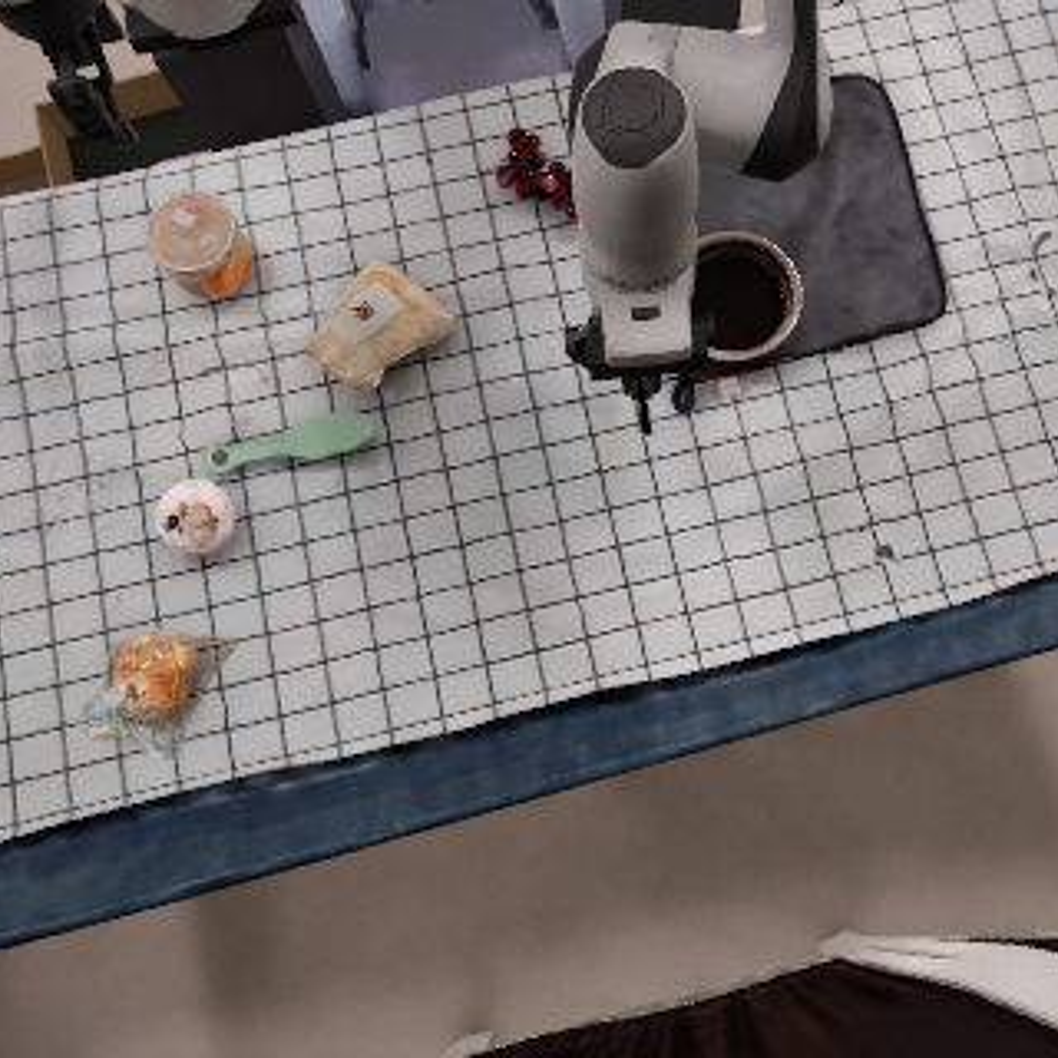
Query: How wide must the gripper open to fit around the pink cake, in millimetres? Leave out the unit.
Result: 68
Query: Between the pink cake at pixel (183,507) and the green brush at pixel (325,438), how far is it, in millimetres? Leave out the unit.
Result: 142
